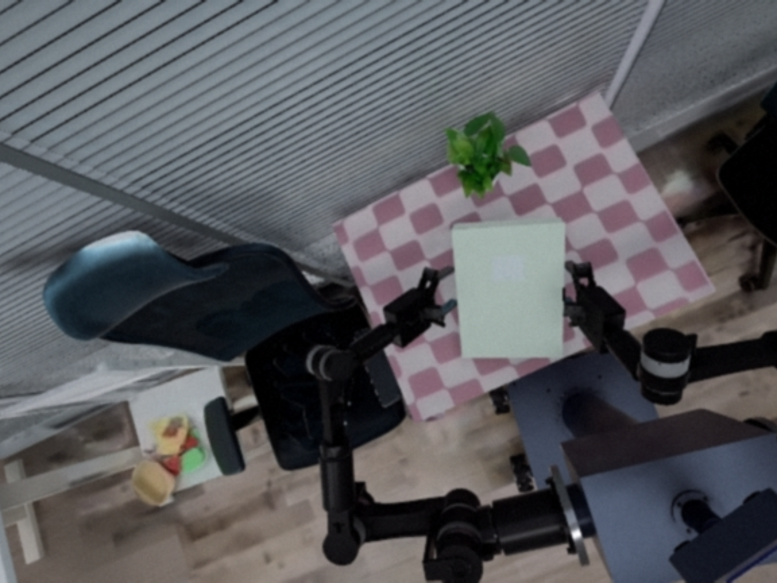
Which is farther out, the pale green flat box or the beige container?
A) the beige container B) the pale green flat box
A
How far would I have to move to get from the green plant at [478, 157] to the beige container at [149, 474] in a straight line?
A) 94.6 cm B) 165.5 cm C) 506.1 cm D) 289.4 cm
B
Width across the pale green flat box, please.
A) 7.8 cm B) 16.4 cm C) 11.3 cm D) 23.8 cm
D
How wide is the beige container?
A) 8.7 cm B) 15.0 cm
B
